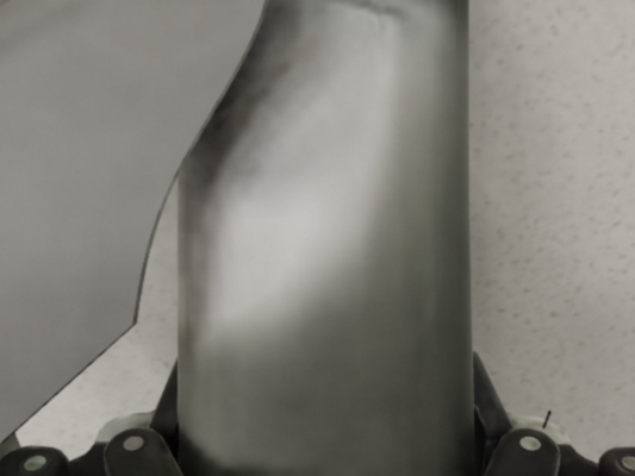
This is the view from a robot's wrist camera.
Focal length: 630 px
Compute the depth of the surface at (545, 130) in camera coordinates. 22 centimeters.
distance from camera to the surface at (247, 157)? 13 centimeters.
What's the spatial distance between the surface at (109, 413) and the surface at (247, 157)? 18 centimeters.
